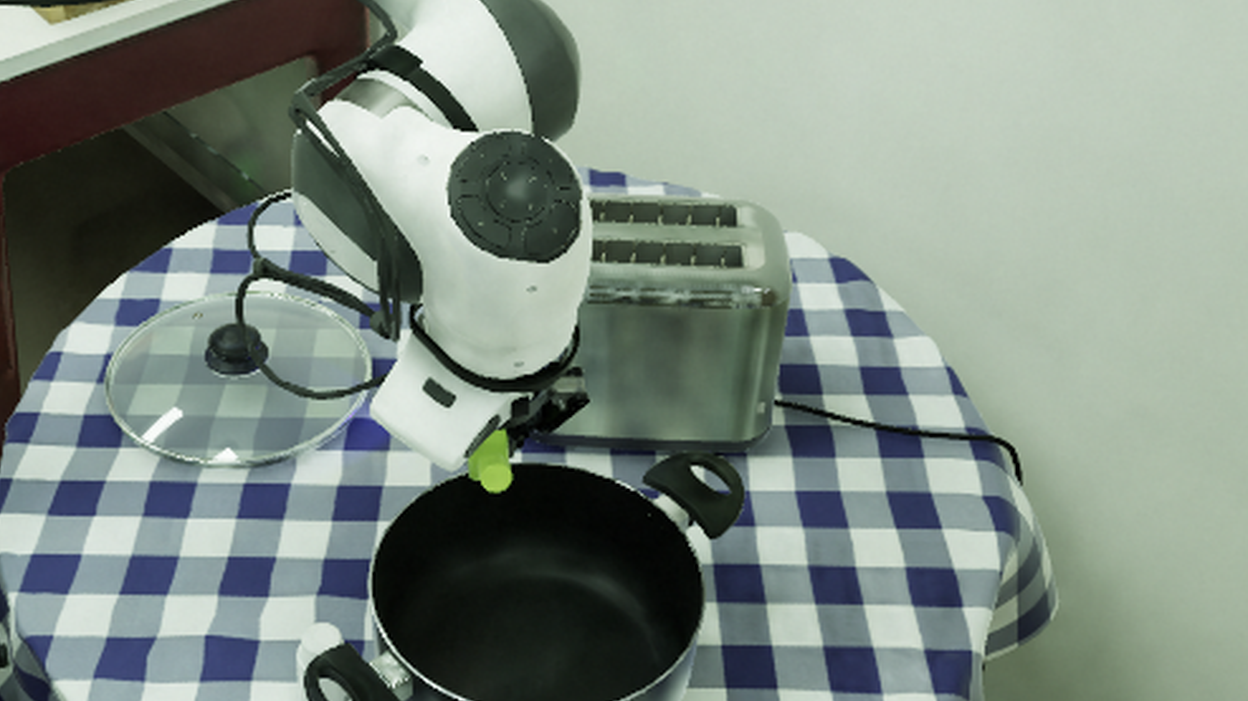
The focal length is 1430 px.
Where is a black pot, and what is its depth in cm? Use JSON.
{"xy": [492, 656], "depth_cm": 111.1}
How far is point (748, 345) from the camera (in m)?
1.19
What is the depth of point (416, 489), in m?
1.25
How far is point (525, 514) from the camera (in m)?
1.16
